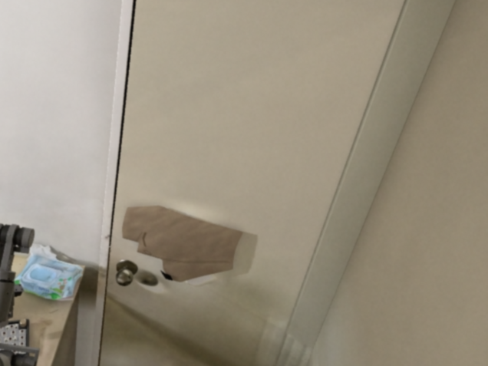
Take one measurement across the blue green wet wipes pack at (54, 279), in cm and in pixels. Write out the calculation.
Physical size ≈ 17.2 cm
Opposite edges: (21, 271), (74, 284)
Apparent size = √((74 − 21)² + (284 − 271)²) = 55 px
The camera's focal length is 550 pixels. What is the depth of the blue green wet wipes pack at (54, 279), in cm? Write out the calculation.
Depth = focal length × physical size / apparent size = 550 × 17.2 / 55 = 172.0 cm
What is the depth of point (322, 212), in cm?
159.1
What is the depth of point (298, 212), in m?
1.59
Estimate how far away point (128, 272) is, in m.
1.68
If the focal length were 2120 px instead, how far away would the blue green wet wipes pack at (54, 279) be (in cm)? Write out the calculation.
Depth = focal length × physical size / apparent size = 2120 × 17.2 / 55 = 663.0 cm
